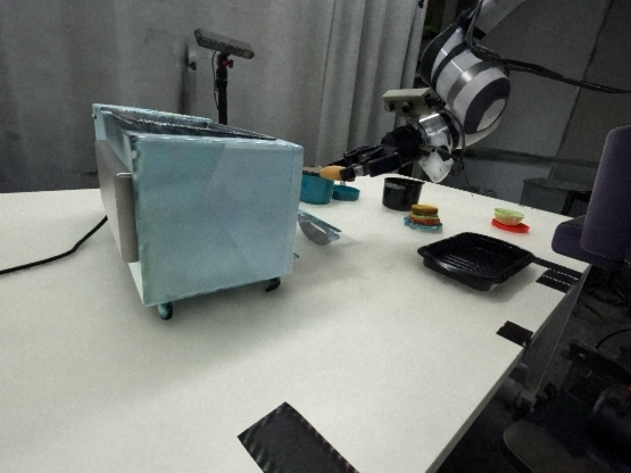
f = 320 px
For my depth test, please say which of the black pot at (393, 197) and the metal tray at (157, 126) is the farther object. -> It would be the black pot.
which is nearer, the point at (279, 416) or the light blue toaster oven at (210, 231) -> The point at (279, 416), by the look of it.
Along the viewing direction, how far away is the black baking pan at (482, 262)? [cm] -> I'd say 63.2 centimetres.
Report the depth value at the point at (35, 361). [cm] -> 31.1 centimetres from the camera.
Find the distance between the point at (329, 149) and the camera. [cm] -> Roughly 161.4 centimetres from the viewpoint.
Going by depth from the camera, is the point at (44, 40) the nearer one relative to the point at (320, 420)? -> no
